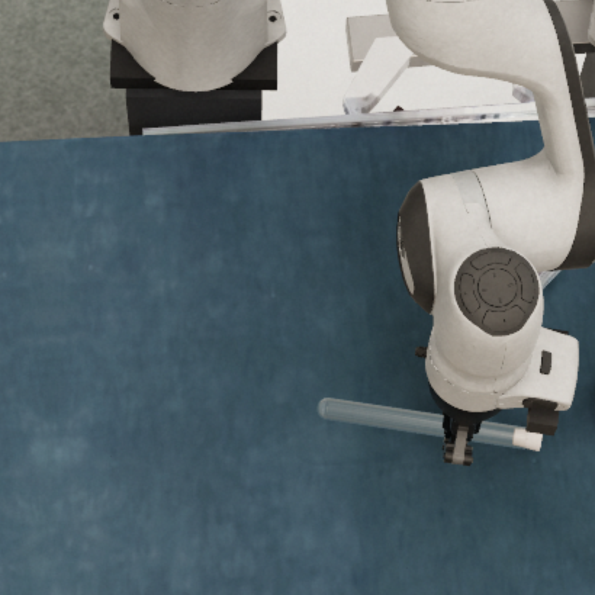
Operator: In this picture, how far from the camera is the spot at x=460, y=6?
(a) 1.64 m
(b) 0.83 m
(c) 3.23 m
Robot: a
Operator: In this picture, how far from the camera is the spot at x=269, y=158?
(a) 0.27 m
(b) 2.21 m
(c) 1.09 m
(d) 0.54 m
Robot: b
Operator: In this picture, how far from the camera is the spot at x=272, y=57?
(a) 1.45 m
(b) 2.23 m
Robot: b
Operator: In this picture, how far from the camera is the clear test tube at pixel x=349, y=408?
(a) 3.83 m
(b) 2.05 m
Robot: b
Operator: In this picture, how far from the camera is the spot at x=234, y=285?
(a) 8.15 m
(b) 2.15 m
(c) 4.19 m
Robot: b
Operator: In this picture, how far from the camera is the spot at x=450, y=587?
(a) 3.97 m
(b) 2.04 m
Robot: b
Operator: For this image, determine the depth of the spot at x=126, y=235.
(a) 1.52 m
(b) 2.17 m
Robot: b
